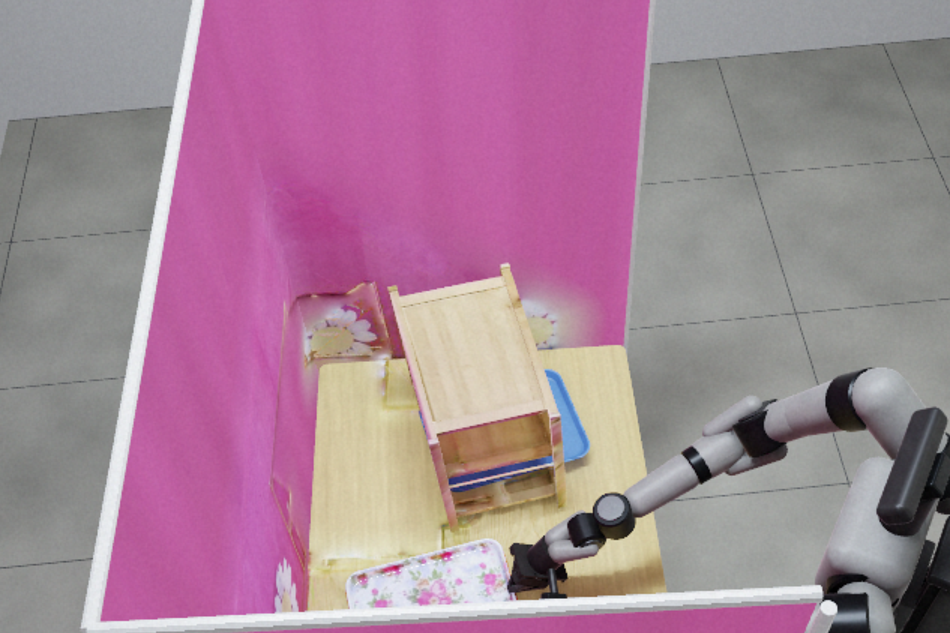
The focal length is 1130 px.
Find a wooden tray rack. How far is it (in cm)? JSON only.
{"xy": [512, 398], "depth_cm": 193.3}
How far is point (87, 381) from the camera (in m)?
3.297
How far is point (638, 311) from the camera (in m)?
3.385
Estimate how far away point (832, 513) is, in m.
2.977
